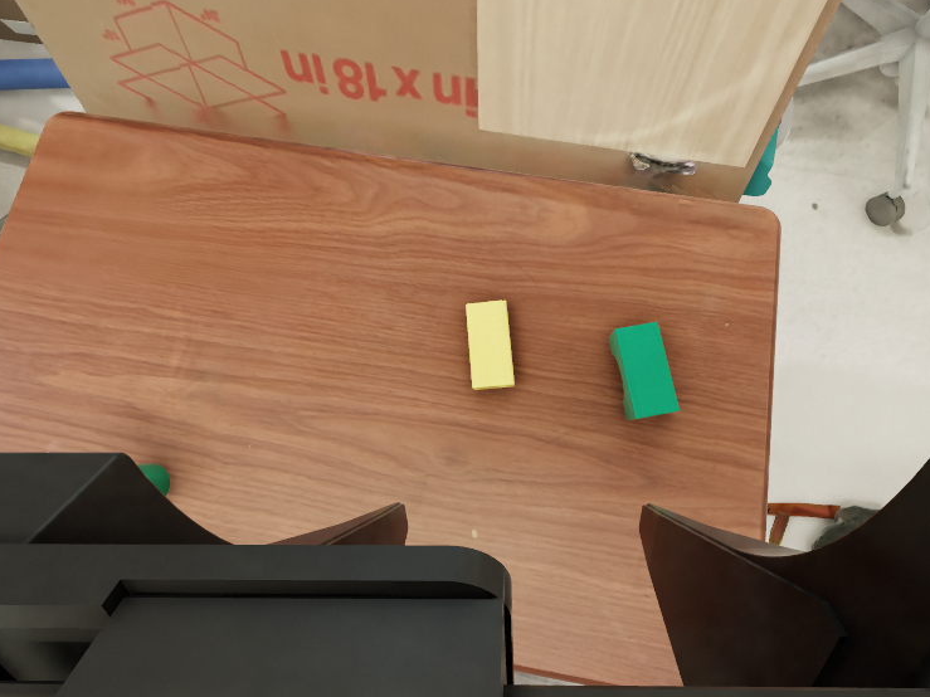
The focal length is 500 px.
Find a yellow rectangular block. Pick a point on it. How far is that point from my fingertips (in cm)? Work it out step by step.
Where the fingertips would meet: at (523, 514), depth ~ 15.6 cm
Yellow rectangular block: at (497, 352), depth ~ 34.4 cm
Forward = object depth - fingertip depth = 34.4 - 15.6 = 18.8 cm
Right of the fingertips ~ -1.3 cm
Down from the fingertips ~ -4.0 cm
Distance = sqrt(forward**2 + right**2 + down**2) = sqrt(18.8**2 + (-1.3)**2 + (-4.0)**2) = 19.3 cm
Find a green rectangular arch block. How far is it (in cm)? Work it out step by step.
Pixel: (649, 400)
Opposite edges: (633, 326), (653, 416)
Span in the image = sqrt((653 - 633)**2 + (416 - 326)**2) = 92 px
Real span ~ 6.0 cm
Distance from the camera = focal length * real span / span in the image = 500 * 6.0 / 92 = 32.6 cm
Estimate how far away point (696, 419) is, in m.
0.35
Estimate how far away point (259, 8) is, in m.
0.37
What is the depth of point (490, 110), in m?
0.40
